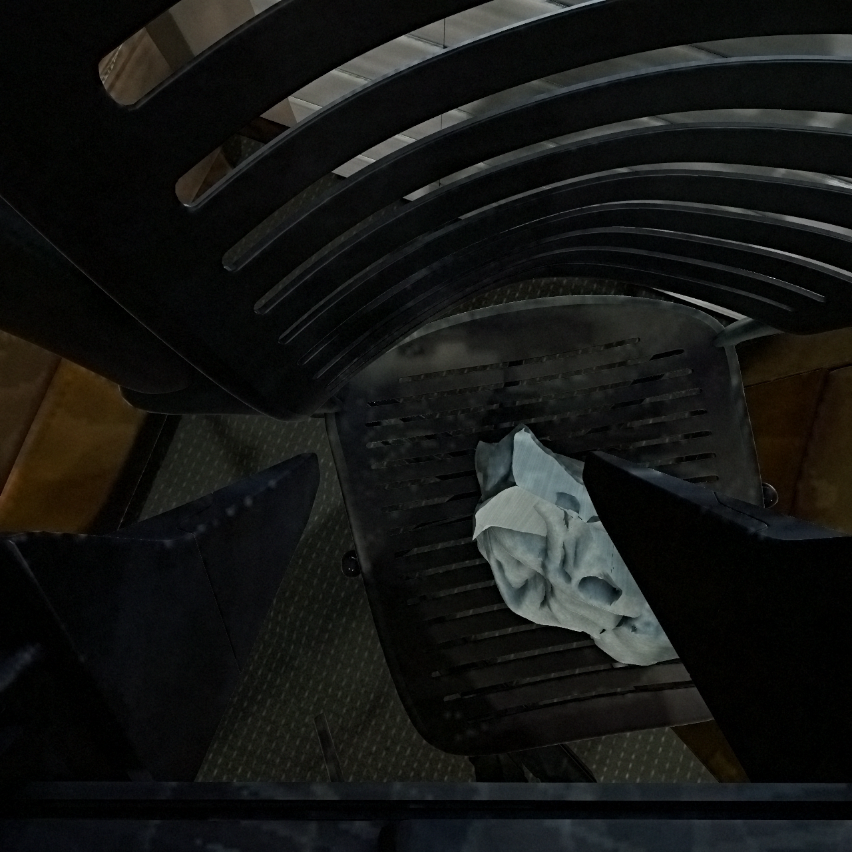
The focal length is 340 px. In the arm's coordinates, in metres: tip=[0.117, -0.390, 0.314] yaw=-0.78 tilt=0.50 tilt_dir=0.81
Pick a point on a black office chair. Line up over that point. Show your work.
Black office chair: at (156, 305)
Spot straight below the gripper: (437, 464)
Error right in the image ≈ -0.109 m
Error up in the image ≈ 0.060 m
Image right, in the arm's axes = (cos(yaw), sin(yaw)) = (cos(-0.78), sin(-0.78)) = (0.711, -0.703)
Image up, in the arm's axes = (-sin(yaw), cos(yaw)) = (0.703, 0.711)
Move = error right · image right + error up · image up = -0.109 · (0.711, -0.703) + 0.060 · (0.703, 0.711) = (-0.035, 0.119) m
Target = tip + move = (0.117, -0.390) + (-0.035, 0.119) = (0.082, -0.271) m
Length of the move = √((-0.035)² + 0.119²) = 0.124 m
Lined up before moving (within 0.02 m)? 0.124 ≥ 0.02, so no
